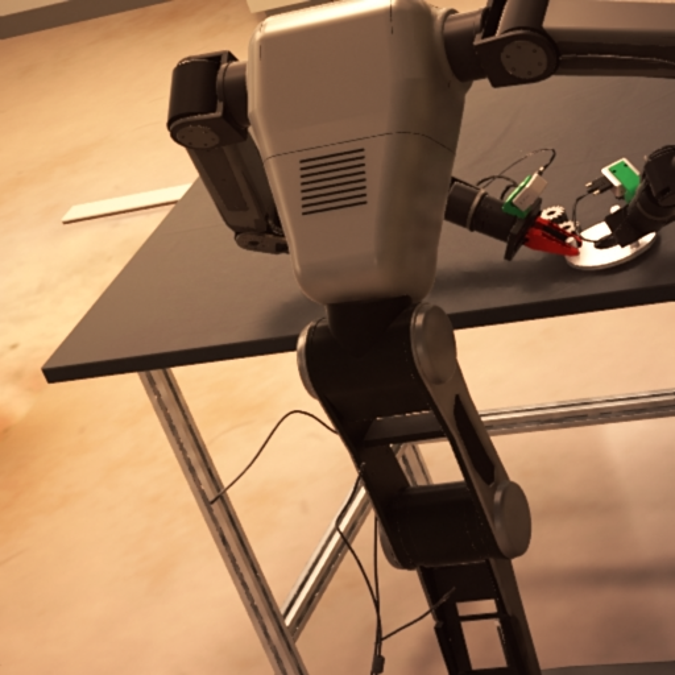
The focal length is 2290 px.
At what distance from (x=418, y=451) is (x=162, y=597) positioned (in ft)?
2.192

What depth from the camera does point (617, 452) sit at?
466.3cm

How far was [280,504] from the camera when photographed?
4975 mm

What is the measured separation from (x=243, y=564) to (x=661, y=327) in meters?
1.488

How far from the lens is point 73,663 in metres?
4.706

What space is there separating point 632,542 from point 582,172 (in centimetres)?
100.5

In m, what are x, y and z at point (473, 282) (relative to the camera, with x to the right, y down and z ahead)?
(0.203, -0.081, 3.411)

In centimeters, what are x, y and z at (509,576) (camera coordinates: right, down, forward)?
(23.7, 32.9, 315.5)

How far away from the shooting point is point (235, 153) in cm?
323.9

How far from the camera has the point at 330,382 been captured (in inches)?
117.76

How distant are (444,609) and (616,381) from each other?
1797 millimetres

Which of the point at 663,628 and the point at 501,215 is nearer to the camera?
the point at 501,215

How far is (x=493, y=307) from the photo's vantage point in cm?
331.8

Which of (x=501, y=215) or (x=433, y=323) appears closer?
(x=433, y=323)

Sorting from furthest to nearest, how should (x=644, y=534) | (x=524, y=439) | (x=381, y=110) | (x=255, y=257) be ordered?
(x=524, y=439) → (x=644, y=534) → (x=255, y=257) → (x=381, y=110)

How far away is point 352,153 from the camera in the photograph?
9.659 feet

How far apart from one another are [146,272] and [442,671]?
94.6 cm

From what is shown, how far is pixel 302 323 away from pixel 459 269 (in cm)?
25.3

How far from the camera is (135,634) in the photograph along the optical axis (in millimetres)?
4718

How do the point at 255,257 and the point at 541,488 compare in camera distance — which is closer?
the point at 255,257

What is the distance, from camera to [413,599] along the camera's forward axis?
14.641ft

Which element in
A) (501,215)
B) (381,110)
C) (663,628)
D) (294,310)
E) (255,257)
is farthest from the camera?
(663,628)

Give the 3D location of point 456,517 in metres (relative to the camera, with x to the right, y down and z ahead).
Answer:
(0.161, 0.243, 3.094)
